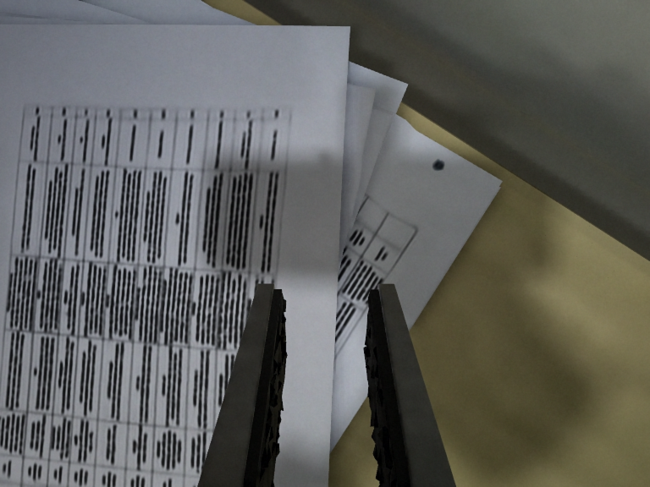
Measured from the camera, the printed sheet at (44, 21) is 28.9 centimetres away.
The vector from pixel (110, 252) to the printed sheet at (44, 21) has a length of 14.9 centimetres.
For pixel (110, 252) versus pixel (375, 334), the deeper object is pixel (110, 252).
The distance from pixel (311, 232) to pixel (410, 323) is 7.6 centimetres.
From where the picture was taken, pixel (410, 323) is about 26.7 centimetres away.
